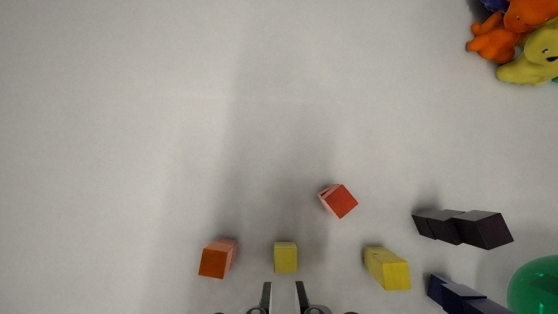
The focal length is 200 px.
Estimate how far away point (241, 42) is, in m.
0.291
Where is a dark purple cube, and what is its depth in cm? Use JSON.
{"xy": [477, 234], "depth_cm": 17.5}
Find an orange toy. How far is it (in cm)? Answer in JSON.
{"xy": [528, 14], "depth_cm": 22.6}
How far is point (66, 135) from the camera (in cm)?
27.4
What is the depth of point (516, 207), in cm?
24.9
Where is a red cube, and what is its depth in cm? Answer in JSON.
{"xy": [343, 204], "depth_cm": 20.3}
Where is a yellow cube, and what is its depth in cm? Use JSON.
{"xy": [282, 261], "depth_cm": 22.0}
